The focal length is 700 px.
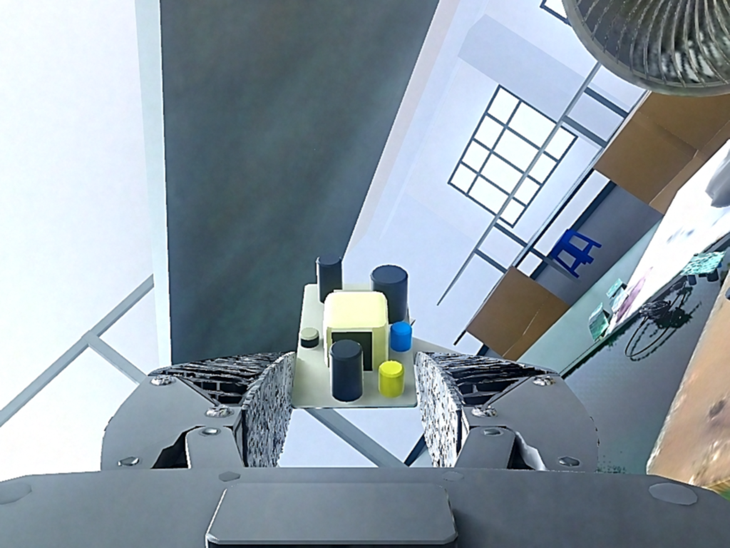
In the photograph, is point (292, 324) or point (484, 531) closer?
point (484, 531)

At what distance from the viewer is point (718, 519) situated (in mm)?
66

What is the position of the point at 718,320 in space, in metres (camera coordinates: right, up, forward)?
(0.193, -0.025, 0.383)

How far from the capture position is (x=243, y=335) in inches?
42.37

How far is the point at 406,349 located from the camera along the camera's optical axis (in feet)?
0.670

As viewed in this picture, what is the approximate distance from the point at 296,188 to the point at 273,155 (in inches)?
5.43

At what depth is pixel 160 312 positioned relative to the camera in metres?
0.751

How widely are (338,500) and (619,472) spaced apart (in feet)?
2.143

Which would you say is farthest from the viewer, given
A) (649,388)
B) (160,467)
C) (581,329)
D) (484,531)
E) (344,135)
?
(581,329)

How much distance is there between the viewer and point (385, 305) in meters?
0.200

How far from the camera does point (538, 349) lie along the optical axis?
163.4 cm

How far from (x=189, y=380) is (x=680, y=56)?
383 millimetres

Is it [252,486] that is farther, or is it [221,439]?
[221,439]

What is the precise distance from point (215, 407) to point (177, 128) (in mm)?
417

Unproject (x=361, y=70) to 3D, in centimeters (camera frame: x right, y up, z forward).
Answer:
(-0.4, 22.5, 77.8)

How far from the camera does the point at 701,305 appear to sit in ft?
2.483

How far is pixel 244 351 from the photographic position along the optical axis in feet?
3.779
